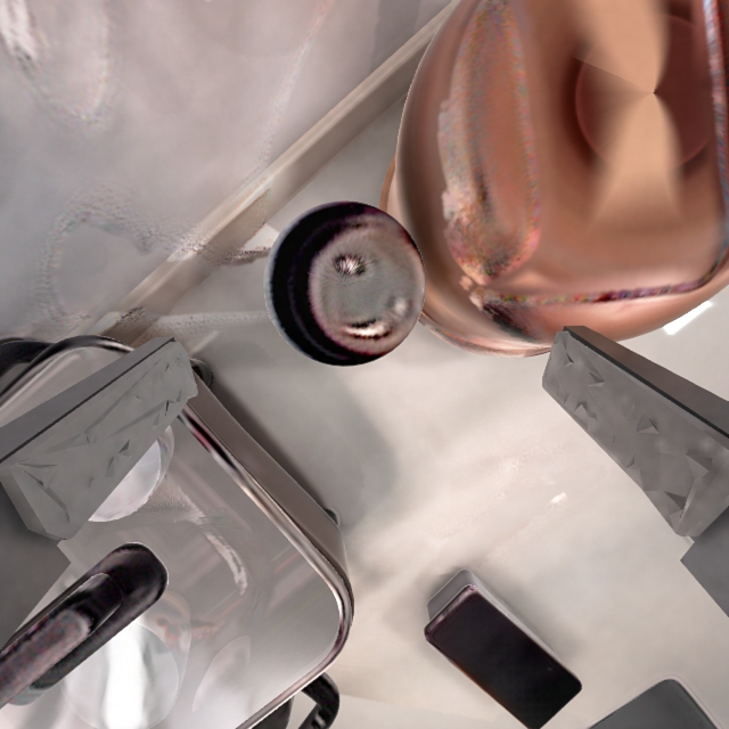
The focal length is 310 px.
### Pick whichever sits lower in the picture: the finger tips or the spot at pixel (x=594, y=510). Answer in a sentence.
In the picture, the spot at pixel (x=594, y=510) appears lower than the finger tips.

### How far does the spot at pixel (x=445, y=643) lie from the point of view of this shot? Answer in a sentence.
The spot at pixel (x=445, y=643) lies at roughly 12.5 inches from the camera.

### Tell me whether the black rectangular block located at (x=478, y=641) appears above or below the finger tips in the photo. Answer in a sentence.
The black rectangular block located at (x=478, y=641) appears below the finger tips in the photo.

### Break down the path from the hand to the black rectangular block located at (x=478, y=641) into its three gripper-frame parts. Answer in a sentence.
The TCP reaches the black rectangular block located at (x=478, y=641) after a tool-frame translation of 4.6 inches right, 14.6 inches down and 3.1 inches forward.

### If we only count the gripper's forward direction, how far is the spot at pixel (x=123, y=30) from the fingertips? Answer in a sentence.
Depth-wise, along the approach, the spot at pixel (x=123, y=30) lies in front of the fingers by 5.4 inches.

